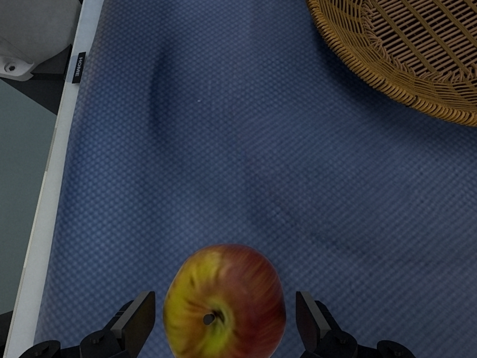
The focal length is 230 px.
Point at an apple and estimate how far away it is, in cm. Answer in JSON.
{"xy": [249, 316], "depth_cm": 11.6}
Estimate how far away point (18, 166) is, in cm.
102.7
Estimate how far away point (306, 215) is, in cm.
20.3
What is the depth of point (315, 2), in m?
0.195
